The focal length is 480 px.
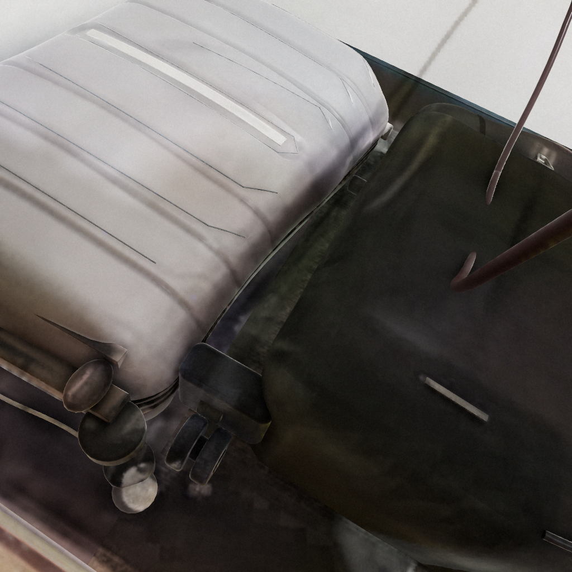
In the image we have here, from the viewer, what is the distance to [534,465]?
332 millimetres

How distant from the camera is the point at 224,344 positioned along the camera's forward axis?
1.986 ft

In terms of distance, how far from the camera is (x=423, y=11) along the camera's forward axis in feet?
2.378

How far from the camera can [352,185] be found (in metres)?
0.742

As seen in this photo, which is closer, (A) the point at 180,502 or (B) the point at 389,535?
(B) the point at 389,535

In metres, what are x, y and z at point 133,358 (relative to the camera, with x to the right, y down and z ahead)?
(-0.116, 0.056, 0.370)

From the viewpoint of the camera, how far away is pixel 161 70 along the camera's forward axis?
0.503 m

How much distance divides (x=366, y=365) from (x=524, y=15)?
0.609 metres

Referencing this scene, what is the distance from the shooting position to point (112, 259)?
38.6cm

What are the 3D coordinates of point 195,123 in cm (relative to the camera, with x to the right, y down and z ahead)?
(-8.8, -15.8, 47.2)

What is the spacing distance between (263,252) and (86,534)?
1.072 ft

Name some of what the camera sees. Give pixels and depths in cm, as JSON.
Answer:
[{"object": "rounded disc", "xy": [126, 495], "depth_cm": 46.2}]

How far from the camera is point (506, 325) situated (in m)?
0.385

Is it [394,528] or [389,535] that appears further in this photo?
[389,535]

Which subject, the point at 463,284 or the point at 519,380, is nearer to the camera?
the point at 463,284

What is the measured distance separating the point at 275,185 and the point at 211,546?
368 millimetres

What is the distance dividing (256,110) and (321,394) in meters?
0.320

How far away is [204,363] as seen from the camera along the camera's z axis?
397mm
